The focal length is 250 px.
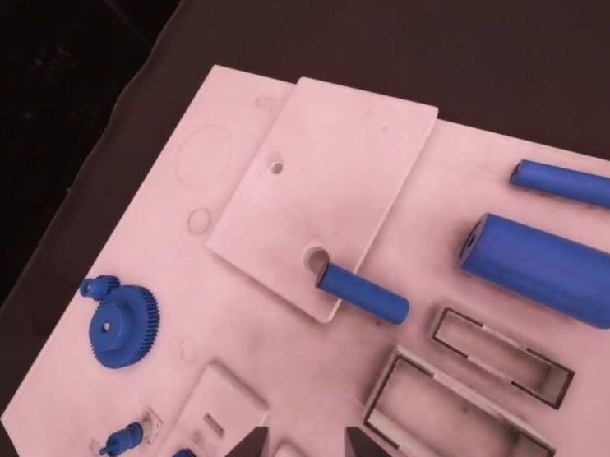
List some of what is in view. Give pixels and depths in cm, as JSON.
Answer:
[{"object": "large blue cylinder", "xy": [524, 253], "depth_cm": 11.1}, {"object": "thin blue rod", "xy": [576, 189], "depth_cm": 12.8}, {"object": "blue peg", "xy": [395, 311], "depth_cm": 13.3}, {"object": "small blue gear", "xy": [99, 288], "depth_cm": 20.4}, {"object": "large blue round gear", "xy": [138, 324], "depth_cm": 18.9}, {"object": "small blue stepped cylinder", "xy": [133, 430], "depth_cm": 16.1}]

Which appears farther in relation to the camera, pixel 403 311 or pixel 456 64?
pixel 456 64

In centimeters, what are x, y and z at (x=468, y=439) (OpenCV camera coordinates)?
(8.1, 10.5, 12.5)

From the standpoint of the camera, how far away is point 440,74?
0.186m

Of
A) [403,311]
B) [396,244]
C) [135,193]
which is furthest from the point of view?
[135,193]

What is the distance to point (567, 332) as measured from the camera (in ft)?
0.408

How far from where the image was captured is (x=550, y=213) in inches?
5.49

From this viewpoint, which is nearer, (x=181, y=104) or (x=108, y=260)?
(x=108, y=260)

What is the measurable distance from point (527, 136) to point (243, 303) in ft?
0.698

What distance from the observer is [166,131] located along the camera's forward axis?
26.0 centimetres

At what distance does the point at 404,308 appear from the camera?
134 millimetres

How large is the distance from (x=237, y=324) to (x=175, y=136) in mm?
188

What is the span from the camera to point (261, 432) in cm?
7.1

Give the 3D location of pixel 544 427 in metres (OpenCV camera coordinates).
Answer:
(0.112, 0.094, 0.118)

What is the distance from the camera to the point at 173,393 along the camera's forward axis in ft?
0.582

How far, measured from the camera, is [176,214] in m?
0.219

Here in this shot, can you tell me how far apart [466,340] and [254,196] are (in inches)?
6.16

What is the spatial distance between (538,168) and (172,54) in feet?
1.159
